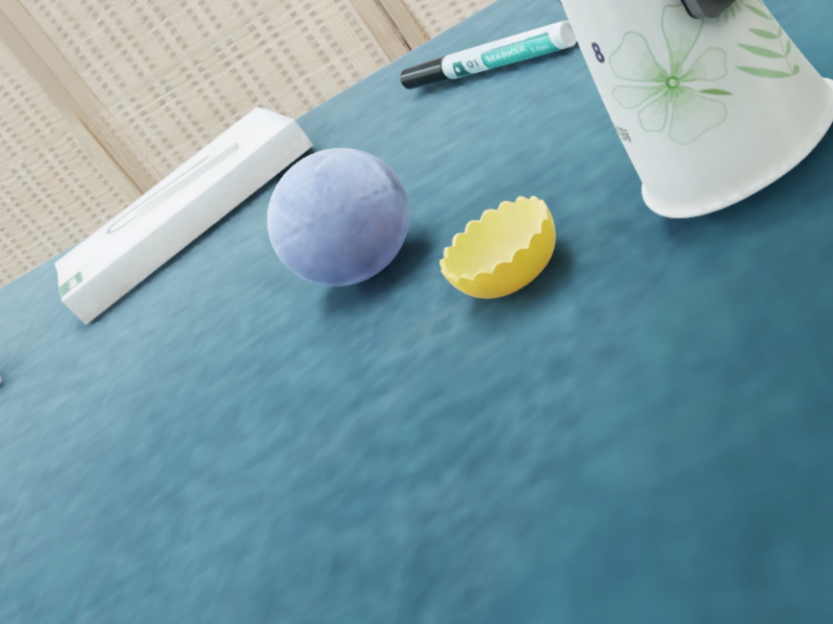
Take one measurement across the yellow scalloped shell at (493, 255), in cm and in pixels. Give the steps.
Real span ≈ 4.5 cm
Opposite edges: (452, 284), (551, 216)
Apparent span = √((551 − 452)² + (284 − 216)²) = 120 px
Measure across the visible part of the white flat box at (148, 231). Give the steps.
Real span ≈ 18.9 cm
Opposite edges: (61, 300), (292, 119)
Apparent span = √((292 − 61)² + (300 − 119)²) = 293 px
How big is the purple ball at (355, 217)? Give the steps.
Real span ≈ 6.2 cm
Opposite edges: (267, 217), (409, 217)
Apparent span = 409 − 267 = 142 px
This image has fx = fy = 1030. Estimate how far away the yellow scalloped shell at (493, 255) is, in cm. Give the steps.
Depth = focal length × real span / apparent span = 1030 × 4.5 / 120 = 38.6 cm
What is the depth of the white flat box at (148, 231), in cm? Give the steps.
Depth = focal length × real span / apparent span = 1030 × 18.9 / 293 = 66.4 cm
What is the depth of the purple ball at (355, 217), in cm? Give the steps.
Depth = focal length × real span / apparent span = 1030 × 6.2 / 142 = 45.0 cm
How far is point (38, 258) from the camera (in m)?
1.624
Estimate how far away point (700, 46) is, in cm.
31.6
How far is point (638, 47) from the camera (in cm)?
31.8
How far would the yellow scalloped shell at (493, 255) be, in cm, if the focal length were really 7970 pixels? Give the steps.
Depth = focal length × real span / apparent span = 7970 × 4.5 / 120 = 298.9 cm
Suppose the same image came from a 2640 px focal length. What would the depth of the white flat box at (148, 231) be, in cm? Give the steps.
Depth = focal length × real span / apparent span = 2640 × 18.9 / 293 = 170.3 cm
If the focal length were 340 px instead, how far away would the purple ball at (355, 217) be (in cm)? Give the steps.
Depth = focal length × real span / apparent span = 340 × 6.2 / 142 = 14.8 cm
